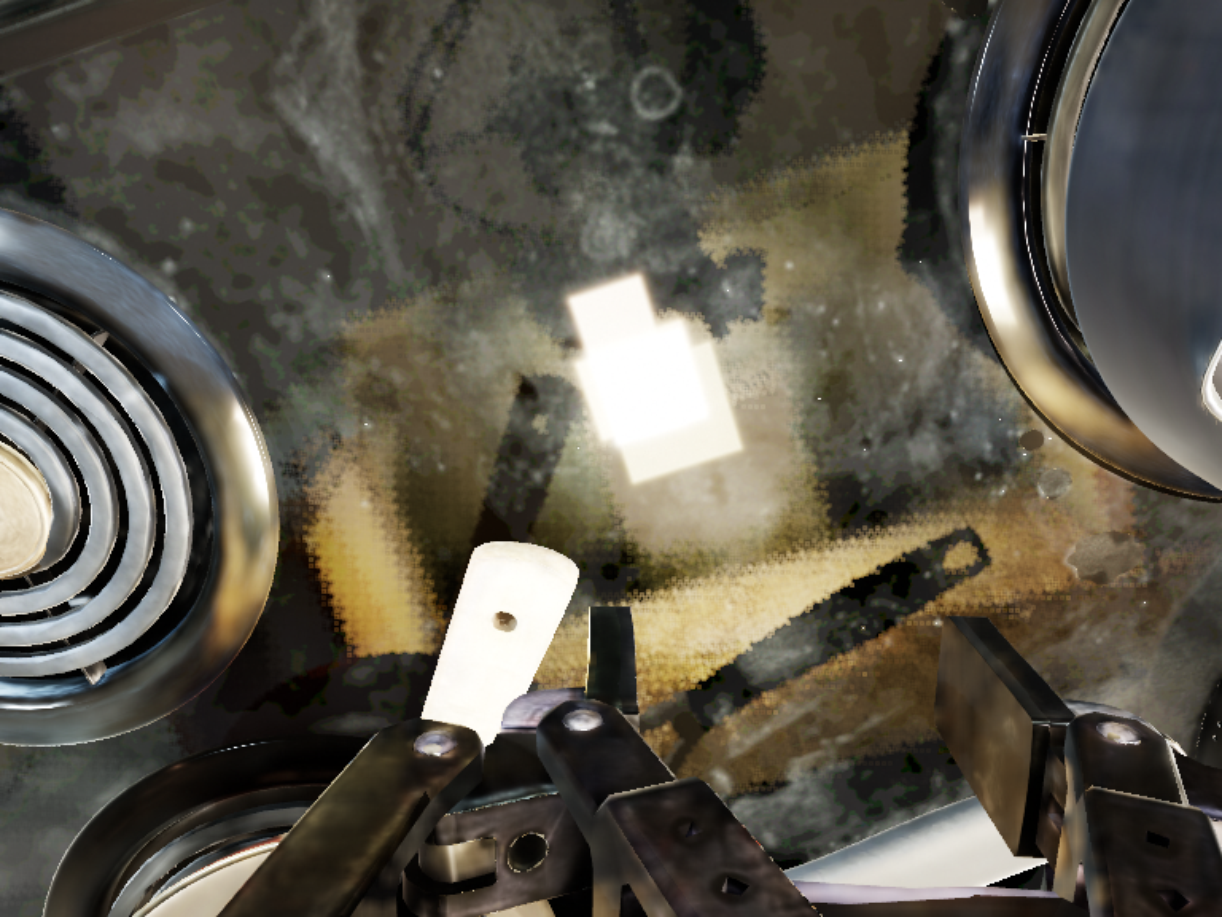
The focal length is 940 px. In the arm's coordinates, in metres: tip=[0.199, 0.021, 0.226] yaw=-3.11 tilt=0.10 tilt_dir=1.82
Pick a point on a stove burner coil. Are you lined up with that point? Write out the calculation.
Stove burner coil: at (32, 516)
Spot straight below the gripper: (691, 414)
Offset right in the image ≈ -0.213 m
Offset up in the image ≈ -0.034 m
Image right, in the arm's axes = (cos(yaw), sin(yaw)) = (cos(-3.11), sin(-3.11)) = (-1.000, -0.032)
Image up, in the arm's axes = (-sin(yaw), cos(yaw)) = (0.032, -1.000)
Move = offset right × image right + offset up × image up = -0.213 × (-1.000, -0.032) + (-0.034) × (0.032, -1.000) = (0.212, 0.041) m
Target = tip + move = (0.199, 0.021) + (0.212, 0.041) = (0.411, 0.062) m
Length of the move = √(0.212² + 0.041²) = 0.216 m
Lined up (within 0.02 m)? 0.216 ≥ 0.02, so no
